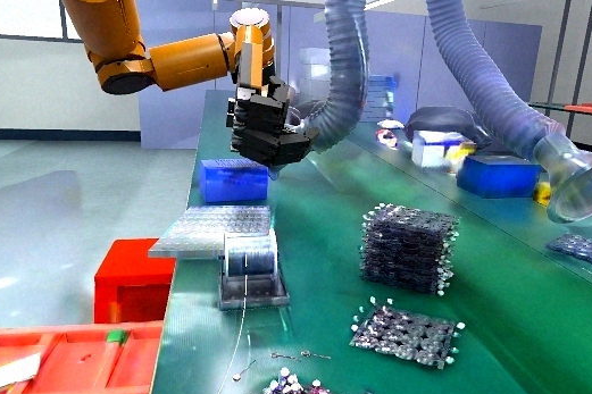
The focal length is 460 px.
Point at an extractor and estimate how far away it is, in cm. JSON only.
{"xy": [589, 187], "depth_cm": 92.7}
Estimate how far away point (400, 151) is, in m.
1.796
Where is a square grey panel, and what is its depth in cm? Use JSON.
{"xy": [436, 323], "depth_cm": 57.1}
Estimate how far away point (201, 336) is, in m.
0.523
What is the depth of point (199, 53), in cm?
88.4
